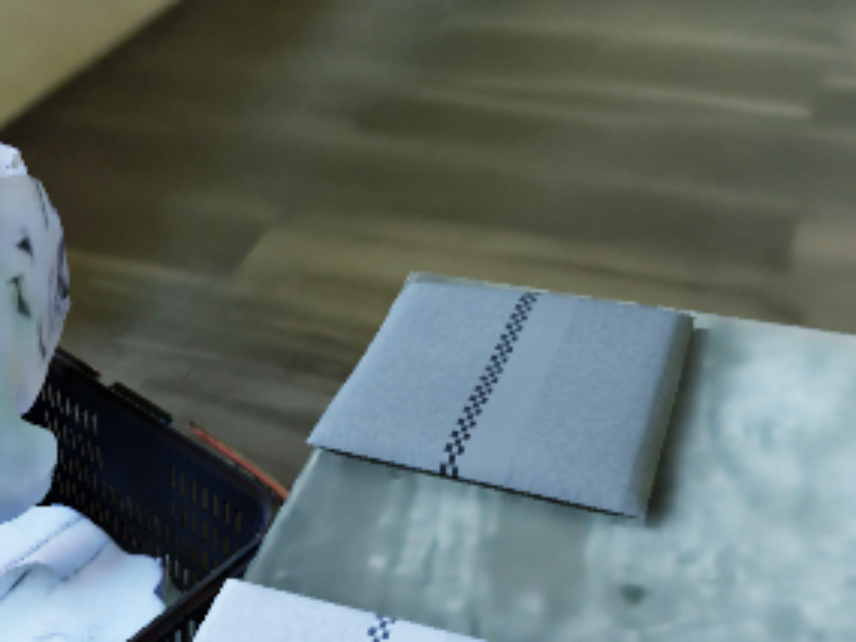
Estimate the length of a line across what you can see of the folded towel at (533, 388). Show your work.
Physical span ~ 14.3 cm
Endpoints: (368, 352), (669, 419)
Span in pixels = sqrt((669 - 368)**2 + (419 - 352)**2) = 308 px
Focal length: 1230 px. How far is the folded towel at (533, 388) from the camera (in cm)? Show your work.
Distance = focal length * physical span / span in pixels = 1230 * 14.3 / 308 = 57.1 cm
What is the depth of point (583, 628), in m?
0.459
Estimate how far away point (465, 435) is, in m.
0.533
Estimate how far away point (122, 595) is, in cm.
90.2
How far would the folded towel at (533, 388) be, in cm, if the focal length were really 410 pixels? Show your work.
Distance = focal length * physical span / span in pixels = 410 * 14.3 / 308 = 19.0 cm
